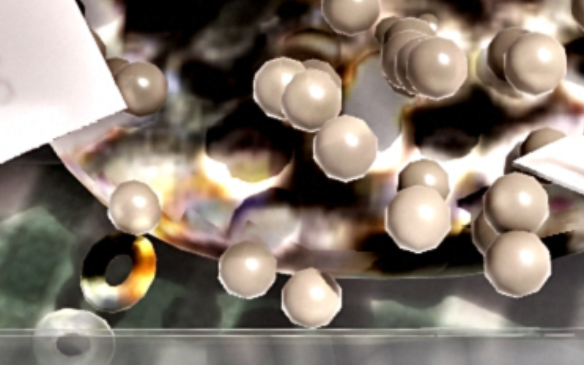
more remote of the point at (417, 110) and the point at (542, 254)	the point at (417, 110)
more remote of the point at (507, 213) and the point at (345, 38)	the point at (345, 38)
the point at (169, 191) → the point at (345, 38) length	2.5 centimetres
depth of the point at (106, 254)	12.4 centimetres
